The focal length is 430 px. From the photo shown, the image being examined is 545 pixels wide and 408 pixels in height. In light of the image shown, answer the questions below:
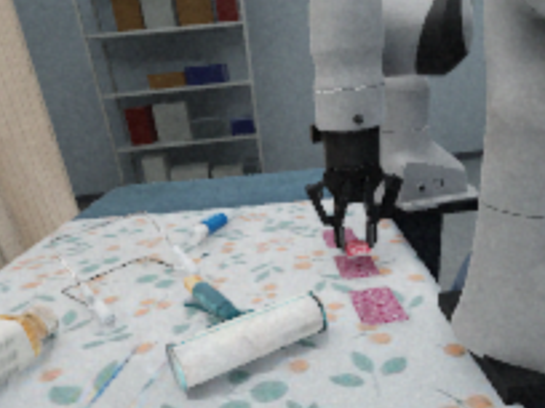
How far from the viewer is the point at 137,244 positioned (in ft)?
2.726

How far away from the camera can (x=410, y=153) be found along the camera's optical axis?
0.806 metres

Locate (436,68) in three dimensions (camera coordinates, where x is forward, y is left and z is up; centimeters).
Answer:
(55.6, -20.9, 16.1)

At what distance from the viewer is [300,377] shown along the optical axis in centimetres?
40.2

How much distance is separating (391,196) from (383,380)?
11.03 inches

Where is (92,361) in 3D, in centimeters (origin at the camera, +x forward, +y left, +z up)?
(47.4, 20.0, -18.3)

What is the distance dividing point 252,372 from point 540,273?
0.282 metres

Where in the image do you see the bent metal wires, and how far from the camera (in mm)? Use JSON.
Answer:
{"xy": [84, 289], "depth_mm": 564}

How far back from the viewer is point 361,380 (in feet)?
1.269

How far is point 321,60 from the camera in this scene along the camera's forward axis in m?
0.535

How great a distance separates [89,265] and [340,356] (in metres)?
0.502

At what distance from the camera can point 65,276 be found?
71.5 cm

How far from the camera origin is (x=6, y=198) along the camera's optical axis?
1436 mm

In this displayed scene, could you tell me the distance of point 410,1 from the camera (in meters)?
0.553

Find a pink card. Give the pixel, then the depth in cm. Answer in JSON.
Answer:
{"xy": [372, 305], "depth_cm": 51.1}
